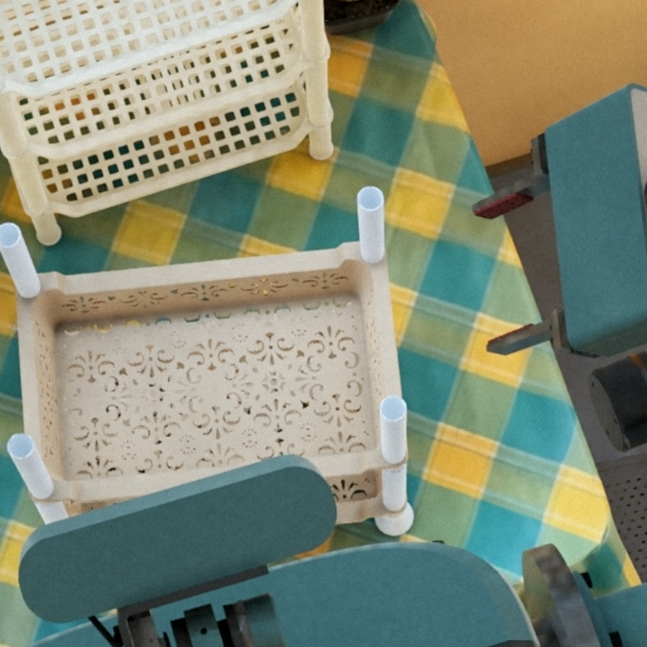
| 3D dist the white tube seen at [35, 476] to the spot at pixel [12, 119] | 0.26 m |
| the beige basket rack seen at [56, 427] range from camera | 1.97 m |
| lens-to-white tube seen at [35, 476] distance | 1.86 m |
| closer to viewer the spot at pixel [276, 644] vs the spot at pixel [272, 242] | the spot at pixel [276, 644] |
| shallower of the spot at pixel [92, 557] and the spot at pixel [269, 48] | the spot at pixel [92, 557] |
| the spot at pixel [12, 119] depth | 1.92 m |
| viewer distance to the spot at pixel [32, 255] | 2.17 m |
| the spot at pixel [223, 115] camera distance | 2.16 m |
